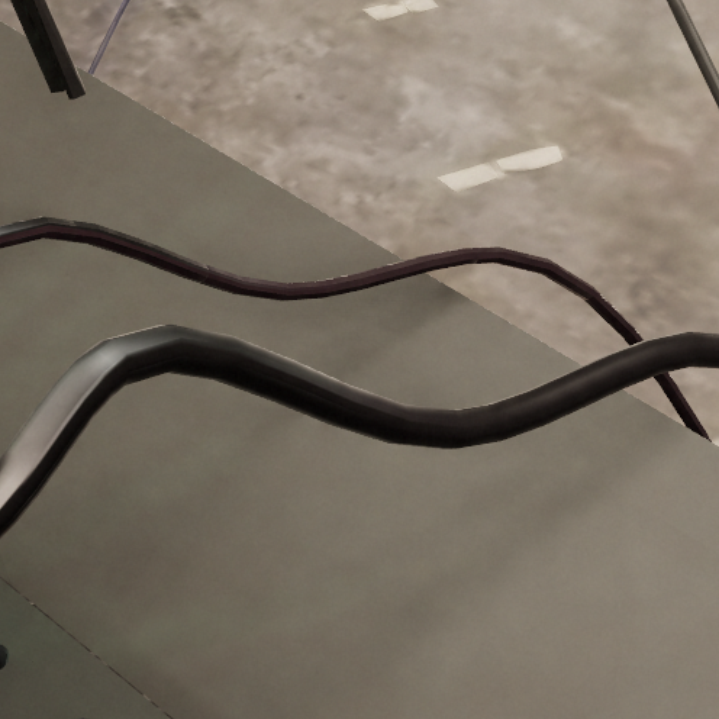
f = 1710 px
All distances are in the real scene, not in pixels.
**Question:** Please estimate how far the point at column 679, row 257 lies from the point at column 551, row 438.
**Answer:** 124 centimeters

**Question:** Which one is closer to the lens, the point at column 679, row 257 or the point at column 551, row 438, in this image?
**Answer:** the point at column 551, row 438

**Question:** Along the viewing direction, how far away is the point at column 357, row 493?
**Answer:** 37 centimeters

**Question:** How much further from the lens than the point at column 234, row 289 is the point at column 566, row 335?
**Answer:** 118 centimeters

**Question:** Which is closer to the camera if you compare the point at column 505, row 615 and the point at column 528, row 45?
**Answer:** the point at column 505, row 615

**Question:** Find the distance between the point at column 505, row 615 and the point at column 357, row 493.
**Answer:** 4 centimeters

